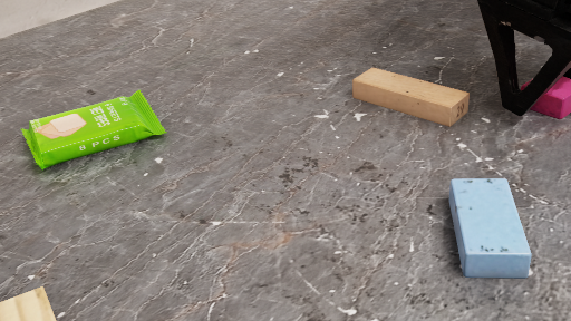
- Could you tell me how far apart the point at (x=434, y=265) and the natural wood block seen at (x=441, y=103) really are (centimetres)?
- Around 14.1 cm
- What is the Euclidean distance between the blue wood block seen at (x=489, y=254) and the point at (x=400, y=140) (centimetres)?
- Around 13.0 cm
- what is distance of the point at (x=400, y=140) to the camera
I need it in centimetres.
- Around 41.2 cm
